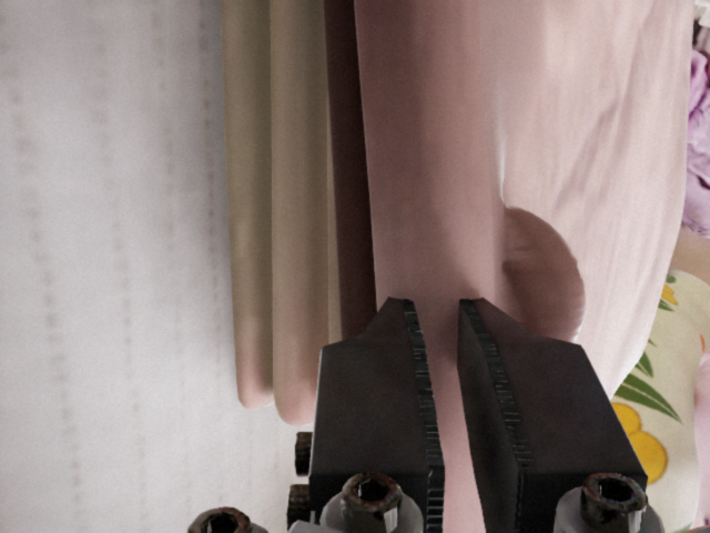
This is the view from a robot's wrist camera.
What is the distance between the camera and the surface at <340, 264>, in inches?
5 in.
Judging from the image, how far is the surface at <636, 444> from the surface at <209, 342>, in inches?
34 in.
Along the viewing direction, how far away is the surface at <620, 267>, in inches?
10 in.
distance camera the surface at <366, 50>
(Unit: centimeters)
11 cm.
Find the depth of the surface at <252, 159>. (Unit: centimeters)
15 cm.
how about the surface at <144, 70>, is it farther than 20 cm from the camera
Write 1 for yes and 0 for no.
0
